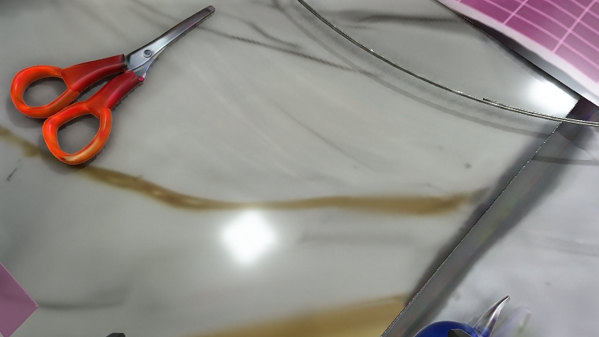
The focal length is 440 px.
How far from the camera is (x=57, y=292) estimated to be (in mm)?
210

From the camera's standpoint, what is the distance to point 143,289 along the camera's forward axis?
211 mm

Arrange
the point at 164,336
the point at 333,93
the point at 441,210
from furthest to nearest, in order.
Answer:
1. the point at 333,93
2. the point at 441,210
3. the point at 164,336

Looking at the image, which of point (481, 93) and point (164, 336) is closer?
point (164, 336)

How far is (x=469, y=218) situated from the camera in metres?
0.22

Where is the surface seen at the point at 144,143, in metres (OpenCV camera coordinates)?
(-0.083, -0.014, 0.237)

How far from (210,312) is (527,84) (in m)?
0.21

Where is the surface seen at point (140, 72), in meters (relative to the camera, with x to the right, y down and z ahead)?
(-0.090, -0.054, 0.248)

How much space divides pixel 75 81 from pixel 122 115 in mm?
30

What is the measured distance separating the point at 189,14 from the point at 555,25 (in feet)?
0.71

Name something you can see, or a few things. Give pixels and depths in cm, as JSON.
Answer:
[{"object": "red handled scissors", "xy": [82, 75], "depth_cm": 24.1}]

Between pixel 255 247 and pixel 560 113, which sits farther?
pixel 560 113

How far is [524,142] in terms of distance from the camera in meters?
0.24

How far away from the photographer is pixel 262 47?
258 mm

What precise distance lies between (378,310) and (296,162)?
8.4cm

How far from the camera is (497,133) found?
239 millimetres

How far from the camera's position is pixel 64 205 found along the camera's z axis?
22.5 centimetres

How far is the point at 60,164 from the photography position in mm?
233
